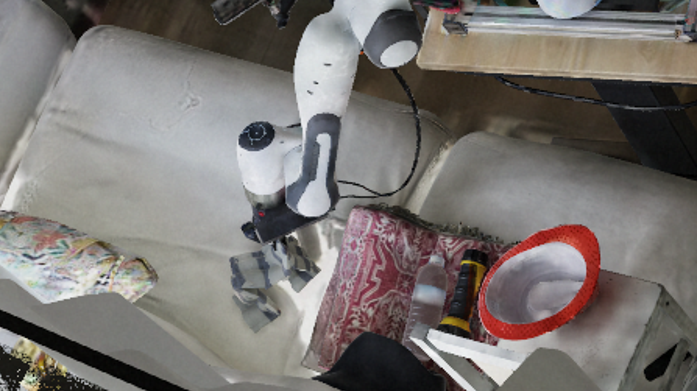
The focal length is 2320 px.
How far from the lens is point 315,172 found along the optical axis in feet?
13.783

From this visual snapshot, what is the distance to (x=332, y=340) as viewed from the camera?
438.7 cm

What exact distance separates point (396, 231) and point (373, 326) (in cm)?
18.7

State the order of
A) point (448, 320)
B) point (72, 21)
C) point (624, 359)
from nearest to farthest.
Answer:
point (624, 359), point (448, 320), point (72, 21)

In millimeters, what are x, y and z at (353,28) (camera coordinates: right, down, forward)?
(8, -290, 4042)

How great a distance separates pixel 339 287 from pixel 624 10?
76.3cm

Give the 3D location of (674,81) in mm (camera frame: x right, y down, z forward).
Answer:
(576, -201, 4105)

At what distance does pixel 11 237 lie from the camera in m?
4.460

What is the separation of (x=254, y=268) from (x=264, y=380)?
470 mm

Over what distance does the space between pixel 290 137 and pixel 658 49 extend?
69.5 cm

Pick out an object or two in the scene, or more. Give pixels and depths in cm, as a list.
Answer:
- red hat (509, 302): 410.8 cm

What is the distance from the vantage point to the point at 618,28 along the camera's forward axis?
4.121 metres

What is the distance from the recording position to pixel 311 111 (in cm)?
412.9

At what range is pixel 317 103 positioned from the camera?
4121 mm

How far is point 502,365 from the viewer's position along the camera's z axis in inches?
150.60

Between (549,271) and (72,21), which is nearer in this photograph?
(549,271)

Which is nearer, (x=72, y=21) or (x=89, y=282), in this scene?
(x=89, y=282)

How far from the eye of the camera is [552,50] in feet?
13.795
